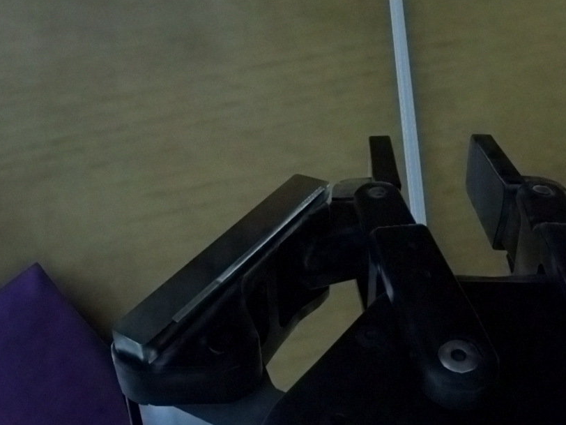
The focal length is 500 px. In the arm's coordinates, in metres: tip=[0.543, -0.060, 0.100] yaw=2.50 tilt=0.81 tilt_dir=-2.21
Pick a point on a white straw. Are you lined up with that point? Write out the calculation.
White straw: pixel (405, 111)
Spot straight below the gripper: (412, 196)
Offset right in the image ≈ -0.001 m
Offset up in the image ≈ 0.040 m
Image right, in the arm's axes = (cos(yaw), sin(yaw)) = (cos(2.50), sin(2.50)) = (-0.801, 0.598)
Image up, in the arm's axes = (-sin(yaw), cos(yaw)) = (-0.598, -0.801)
Move = offset right × image right + offset up × image up = -0.001 × (-0.801, 0.598) + 0.040 × (-0.598, -0.801) = (-0.023, -0.033) m
Target = tip + move = (0.543, -0.060) + (-0.023, -0.033) = (0.520, -0.093) m
Distance to move = √((-0.023)² + (-0.033)²) = 0.040 m
Lined up (within 0.02 m)? 0.040 ≥ 0.02, so no
